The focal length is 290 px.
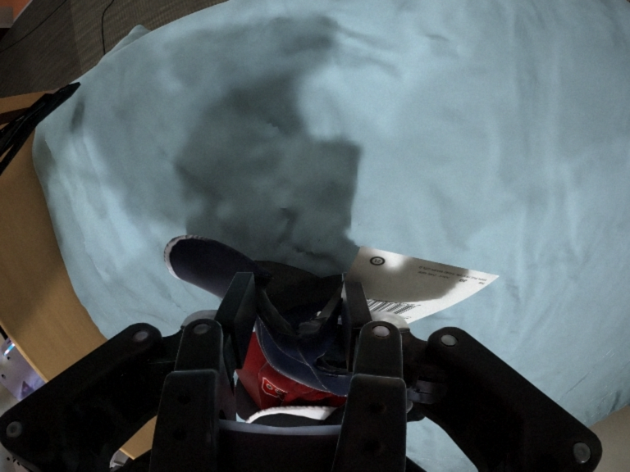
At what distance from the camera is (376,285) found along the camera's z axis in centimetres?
11.1

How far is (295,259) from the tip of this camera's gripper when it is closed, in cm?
21.0

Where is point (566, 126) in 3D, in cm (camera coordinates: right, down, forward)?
(29.5, -12.8, 23.4)

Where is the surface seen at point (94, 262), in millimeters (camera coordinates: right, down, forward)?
(-312, 38, 330)

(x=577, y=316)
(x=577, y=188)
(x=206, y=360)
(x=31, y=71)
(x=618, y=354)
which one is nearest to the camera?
(x=206, y=360)

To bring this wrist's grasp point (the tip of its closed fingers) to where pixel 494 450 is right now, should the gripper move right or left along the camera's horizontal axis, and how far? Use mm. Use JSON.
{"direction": "right", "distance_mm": 54}

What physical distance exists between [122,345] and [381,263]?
86mm

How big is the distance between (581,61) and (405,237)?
31.9cm

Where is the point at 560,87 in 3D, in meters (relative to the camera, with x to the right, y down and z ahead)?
(0.278, -0.168, 0.215)

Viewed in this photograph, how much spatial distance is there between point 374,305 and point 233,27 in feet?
0.855

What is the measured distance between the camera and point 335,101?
0.809ft

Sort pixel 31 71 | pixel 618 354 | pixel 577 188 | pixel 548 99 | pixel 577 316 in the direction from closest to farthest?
pixel 548 99 < pixel 577 188 < pixel 577 316 < pixel 618 354 < pixel 31 71

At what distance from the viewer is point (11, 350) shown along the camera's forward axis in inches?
12.83

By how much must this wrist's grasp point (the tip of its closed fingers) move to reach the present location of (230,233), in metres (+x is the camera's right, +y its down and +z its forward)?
(-0.087, -0.026, 0.189)

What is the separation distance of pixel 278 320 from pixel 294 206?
0.177 m

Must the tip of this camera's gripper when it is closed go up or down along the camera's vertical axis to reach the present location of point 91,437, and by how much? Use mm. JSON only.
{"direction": "down", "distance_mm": 33}

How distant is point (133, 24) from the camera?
0.821 m

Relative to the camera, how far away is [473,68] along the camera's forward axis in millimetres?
221

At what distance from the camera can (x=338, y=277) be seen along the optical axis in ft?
1.073

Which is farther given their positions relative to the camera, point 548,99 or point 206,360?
point 548,99

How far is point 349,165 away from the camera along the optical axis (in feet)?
0.944

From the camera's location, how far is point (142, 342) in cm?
6.8

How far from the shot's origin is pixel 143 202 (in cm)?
30.9

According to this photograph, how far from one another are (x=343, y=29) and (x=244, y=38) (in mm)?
89

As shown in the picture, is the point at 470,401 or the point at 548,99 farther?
the point at 548,99

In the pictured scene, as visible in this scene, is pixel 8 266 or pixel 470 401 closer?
pixel 470 401

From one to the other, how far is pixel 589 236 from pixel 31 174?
2.810 ft
